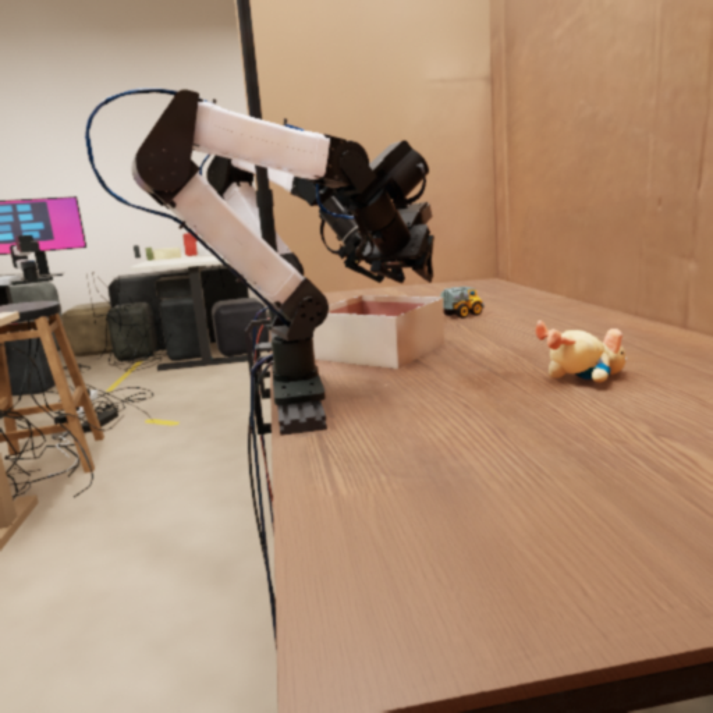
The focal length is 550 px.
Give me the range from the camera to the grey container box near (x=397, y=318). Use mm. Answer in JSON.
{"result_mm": 928}
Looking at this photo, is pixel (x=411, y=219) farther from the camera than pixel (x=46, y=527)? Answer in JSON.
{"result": false}
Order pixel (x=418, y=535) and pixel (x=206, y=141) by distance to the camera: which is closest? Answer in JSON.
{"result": "pixel (x=418, y=535)"}
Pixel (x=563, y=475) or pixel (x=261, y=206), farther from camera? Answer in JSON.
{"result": "pixel (x=261, y=206)"}
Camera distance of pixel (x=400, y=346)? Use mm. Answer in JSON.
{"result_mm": 945}
